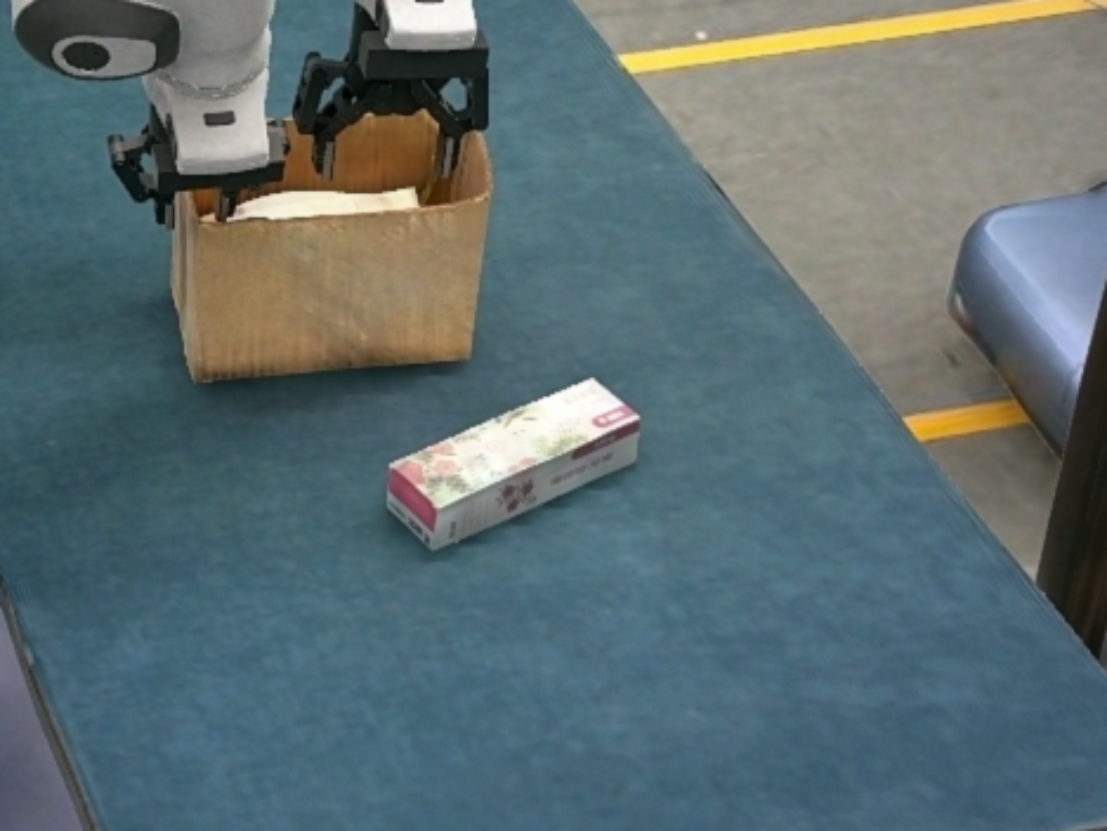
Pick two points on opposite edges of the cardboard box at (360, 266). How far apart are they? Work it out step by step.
True size ≈ 24.7 cm
Edges: (174, 305), (483, 241)
Apparent size = sqrt((483 - 174)^2 + (305 - 241)^2) = 316 px
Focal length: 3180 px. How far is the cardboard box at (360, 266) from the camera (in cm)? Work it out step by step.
Depth = focal length * true size / apparent size = 3180 * 24.7 / 316 = 248.6 cm
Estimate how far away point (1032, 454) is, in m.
3.64
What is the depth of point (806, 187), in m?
4.05
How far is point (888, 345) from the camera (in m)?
3.79
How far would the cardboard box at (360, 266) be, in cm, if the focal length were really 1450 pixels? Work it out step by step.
Depth = focal length * true size / apparent size = 1450 * 24.7 / 316 = 113.3 cm
